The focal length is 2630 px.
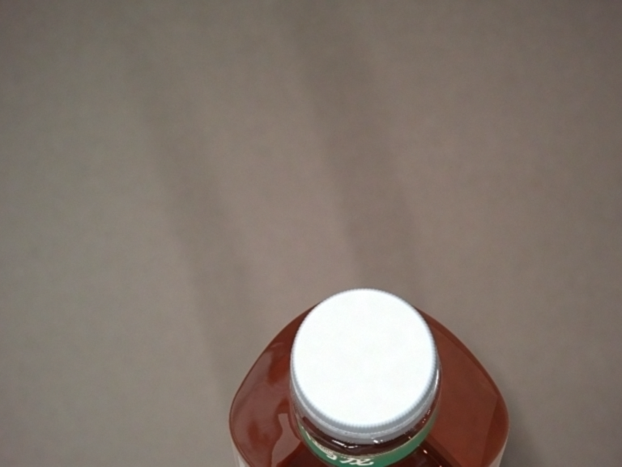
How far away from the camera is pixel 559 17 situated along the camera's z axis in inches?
39.09

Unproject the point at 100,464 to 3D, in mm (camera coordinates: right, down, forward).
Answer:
(-76, 83, 948)

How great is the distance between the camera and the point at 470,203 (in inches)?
38.30

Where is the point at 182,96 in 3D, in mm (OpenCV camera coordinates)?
(-48, -52, 988)

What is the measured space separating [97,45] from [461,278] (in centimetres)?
16.4

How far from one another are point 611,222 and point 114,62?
7.72 inches

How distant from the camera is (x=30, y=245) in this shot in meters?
0.973

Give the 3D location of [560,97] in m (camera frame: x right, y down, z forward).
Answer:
(0.094, -0.051, 0.984)

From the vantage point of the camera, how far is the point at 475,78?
38.85 inches

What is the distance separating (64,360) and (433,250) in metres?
0.141

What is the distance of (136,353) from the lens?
960 millimetres

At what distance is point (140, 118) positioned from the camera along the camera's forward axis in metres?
0.986

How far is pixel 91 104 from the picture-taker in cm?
98.8

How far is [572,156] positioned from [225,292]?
0.454ft

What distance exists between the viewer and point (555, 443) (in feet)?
3.103

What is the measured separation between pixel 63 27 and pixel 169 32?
0.132ft

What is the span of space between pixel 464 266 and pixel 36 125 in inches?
6.65

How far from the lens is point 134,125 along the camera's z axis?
0.985 metres
